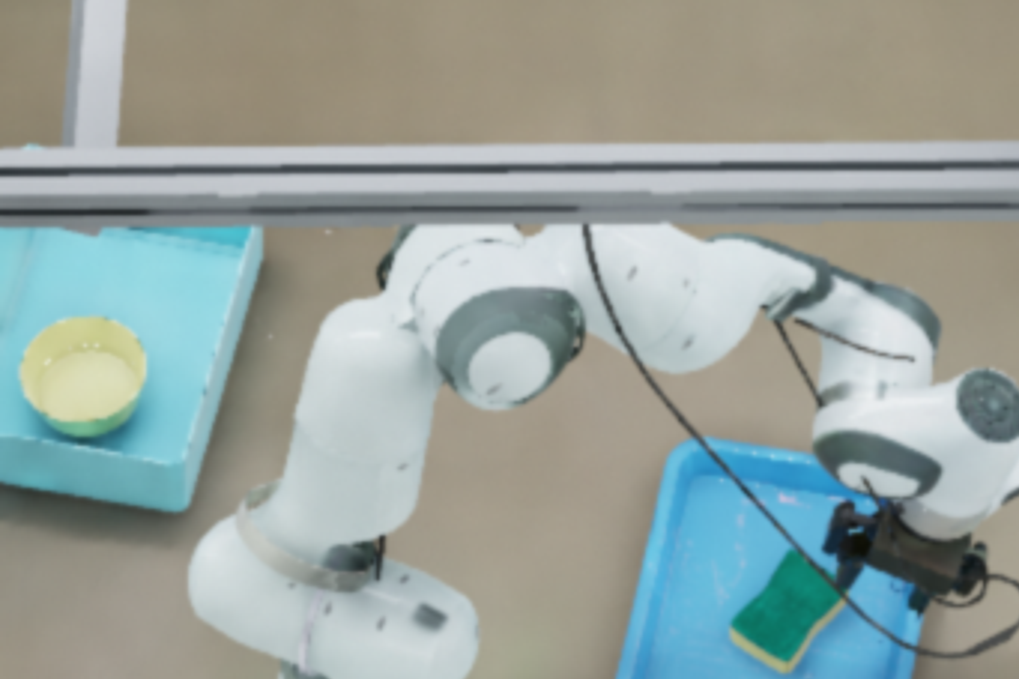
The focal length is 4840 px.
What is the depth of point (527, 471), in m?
4.581
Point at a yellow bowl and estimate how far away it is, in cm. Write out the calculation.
Pixel: (64, 366)
Endpoints: (21, 376), (142, 376)
Size in pixels = 142 - 21 = 121 px
Actual size ≈ 11.4 cm
Depth = focal length · actual size / size in pixels = 4840 · 11.4 / 121 = 456.0 cm
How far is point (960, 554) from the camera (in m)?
4.244
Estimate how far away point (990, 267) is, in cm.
470.4
